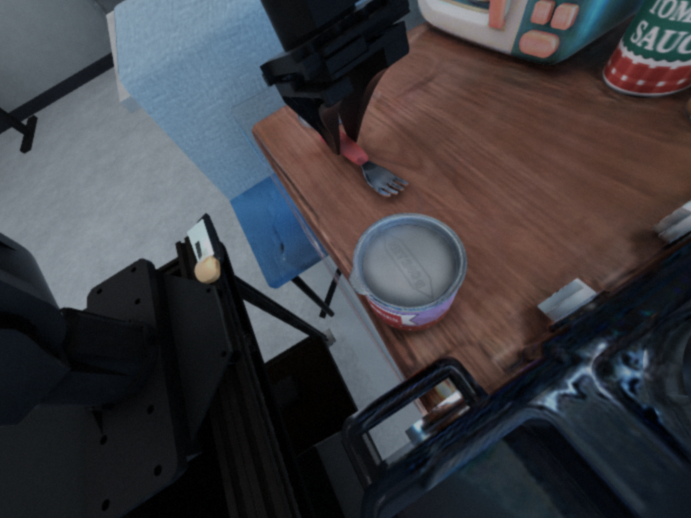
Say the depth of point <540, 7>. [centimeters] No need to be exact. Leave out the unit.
25
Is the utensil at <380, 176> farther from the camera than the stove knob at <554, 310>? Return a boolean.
true
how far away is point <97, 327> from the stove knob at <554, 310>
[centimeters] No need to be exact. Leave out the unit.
30
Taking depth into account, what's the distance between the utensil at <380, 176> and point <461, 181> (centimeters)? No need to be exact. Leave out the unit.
7
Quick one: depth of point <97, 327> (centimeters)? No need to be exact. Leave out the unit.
18
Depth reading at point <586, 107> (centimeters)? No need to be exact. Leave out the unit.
25
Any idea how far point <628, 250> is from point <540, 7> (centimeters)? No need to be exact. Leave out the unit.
24
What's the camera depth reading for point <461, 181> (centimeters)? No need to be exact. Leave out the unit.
25
